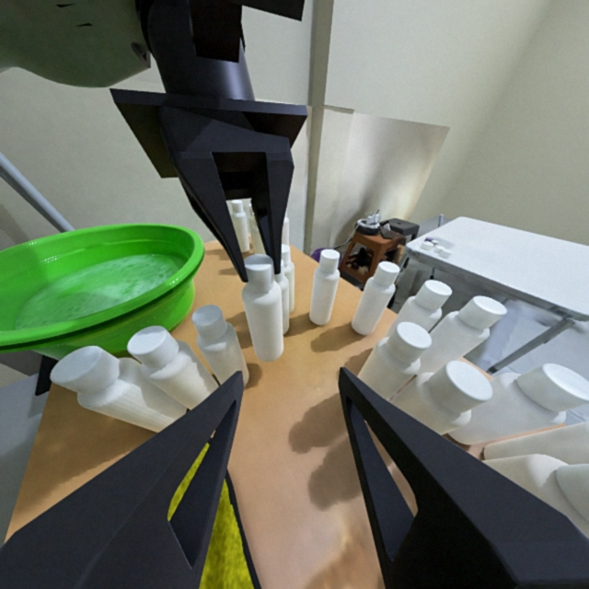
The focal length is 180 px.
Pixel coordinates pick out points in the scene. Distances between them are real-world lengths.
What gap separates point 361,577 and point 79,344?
0.343 m

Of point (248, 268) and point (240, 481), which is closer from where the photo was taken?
point (248, 268)

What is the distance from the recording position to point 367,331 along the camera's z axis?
11.49 inches

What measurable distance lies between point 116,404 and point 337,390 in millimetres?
220

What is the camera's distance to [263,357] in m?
0.206

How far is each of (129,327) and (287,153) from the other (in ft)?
0.858

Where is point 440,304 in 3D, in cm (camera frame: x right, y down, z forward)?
(15.7, 1.0, 18.9)

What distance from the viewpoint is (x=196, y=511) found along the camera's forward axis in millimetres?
66

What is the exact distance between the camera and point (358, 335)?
30.0 cm

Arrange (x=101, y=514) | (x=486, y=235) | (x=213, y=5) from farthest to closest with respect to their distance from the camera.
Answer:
(x=486, y=235)
(x=213, y=5)
(x=101, y=514)

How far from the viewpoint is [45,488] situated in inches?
6.41

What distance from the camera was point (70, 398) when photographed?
0.218 metres

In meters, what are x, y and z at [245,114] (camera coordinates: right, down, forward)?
(-0.029, -0.105, 0.103)

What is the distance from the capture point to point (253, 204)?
0.527 feet

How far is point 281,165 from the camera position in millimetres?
112

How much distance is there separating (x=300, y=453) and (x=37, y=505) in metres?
0.236

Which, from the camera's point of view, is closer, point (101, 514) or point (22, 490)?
point (101, 514)
